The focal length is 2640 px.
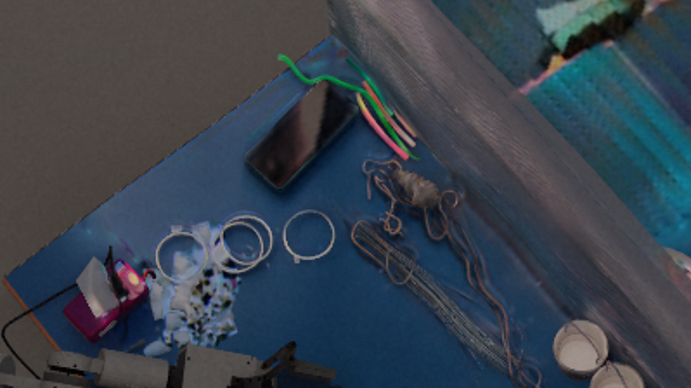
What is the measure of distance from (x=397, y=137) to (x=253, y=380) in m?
0.53

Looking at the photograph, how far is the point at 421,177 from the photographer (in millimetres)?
3673

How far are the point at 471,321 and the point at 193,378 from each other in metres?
0.48

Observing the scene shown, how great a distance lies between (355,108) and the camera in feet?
12.25

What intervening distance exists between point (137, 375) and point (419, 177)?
588 millimetres

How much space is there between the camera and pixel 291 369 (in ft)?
11.13

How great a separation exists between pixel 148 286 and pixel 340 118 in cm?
36.2

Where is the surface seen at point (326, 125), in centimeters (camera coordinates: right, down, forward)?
(-2.7, -9.6, 372.7)

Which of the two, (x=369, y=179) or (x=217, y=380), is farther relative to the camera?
(x=369, y=179)

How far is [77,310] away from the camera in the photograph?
3632 millimetres

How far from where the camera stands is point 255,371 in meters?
3.35

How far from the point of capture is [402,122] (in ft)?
12.21

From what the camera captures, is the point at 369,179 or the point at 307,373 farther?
the point at 369,179

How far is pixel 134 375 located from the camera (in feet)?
10.79

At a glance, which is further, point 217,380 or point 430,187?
point 430,187

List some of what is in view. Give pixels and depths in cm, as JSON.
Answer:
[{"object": "magenta box", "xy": [94, 321], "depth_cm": 362.5}, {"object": "dark phone", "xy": [333, 115], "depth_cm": 373.1}]

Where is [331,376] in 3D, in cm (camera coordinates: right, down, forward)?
(-1.8, 23.5, 339.5)

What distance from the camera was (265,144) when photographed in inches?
146.49
